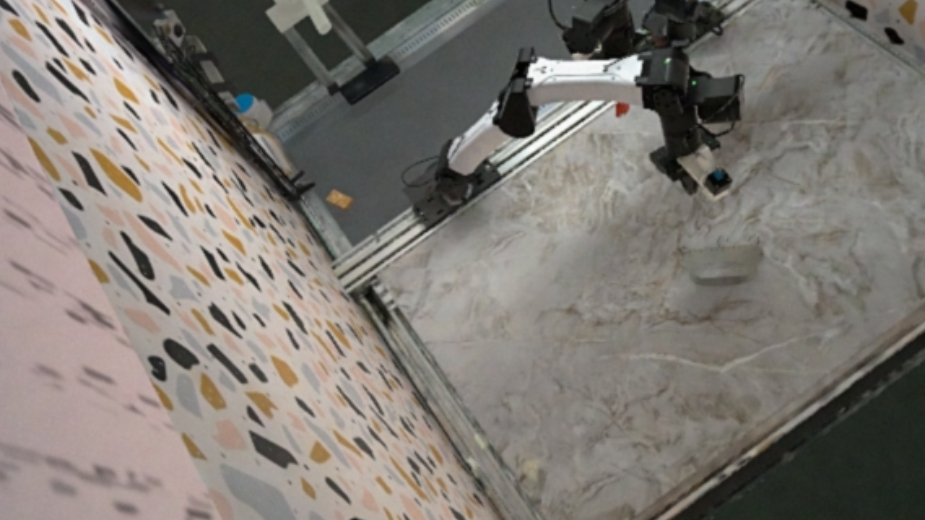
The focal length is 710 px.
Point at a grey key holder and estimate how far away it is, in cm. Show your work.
Position in the image: (693, 257)
Edges: (687, 270), (763, 256)
Size in the image = sqrt((763 - 687)**2 + (270 - 256)**2) = 77 px
Real size ~ 13.9 cm
Depth = focal length * real size / size in the image = 710 * 13.9 / 77 = 128.2 cm
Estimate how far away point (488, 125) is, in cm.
125.3
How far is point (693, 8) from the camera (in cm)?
143.7
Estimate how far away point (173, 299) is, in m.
0.581
